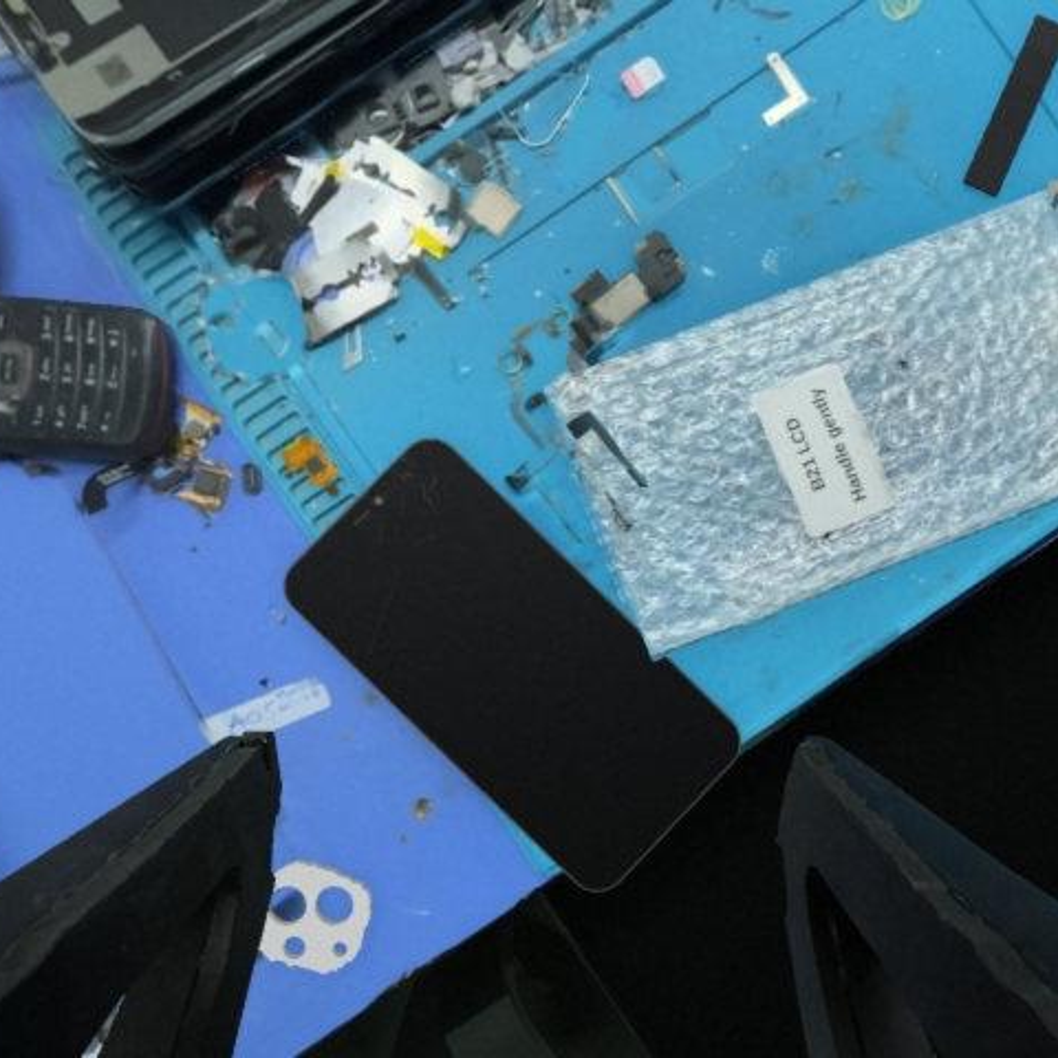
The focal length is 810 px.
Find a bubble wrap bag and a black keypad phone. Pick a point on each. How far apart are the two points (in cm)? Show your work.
Bubble wrap bag: at (754, 424), depth ≈ 25.9 cm
Black keypad phone: at (27, 362), depth ≈ 25.0 cm
Offset in the image plane ≈ 22.6 cm
Depth offset = 25.9 - 25.0 = 0.9 cm
Distance = sqrt(offset in the image plane^2 + depth offset^2) = sqrt(22.6^2 + 0.9^2) = 22.6 cm
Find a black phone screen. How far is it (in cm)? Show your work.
Pixel: (428, 611)
Opposite edges: (350, 505), (676, 823)
Size in pixels = sqrt((676 - 350)^2 + (823 - 505)^2) = 455 px
Real size ≈ 14.4 cm
Depth = focal length * real size / size in pixels = 810 * 14.4 / 455 = 25.6 cm
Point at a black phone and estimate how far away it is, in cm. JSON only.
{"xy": [426, 9], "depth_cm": 24.0}
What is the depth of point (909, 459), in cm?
26.0
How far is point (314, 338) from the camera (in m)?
0.259
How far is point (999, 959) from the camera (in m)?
0.052
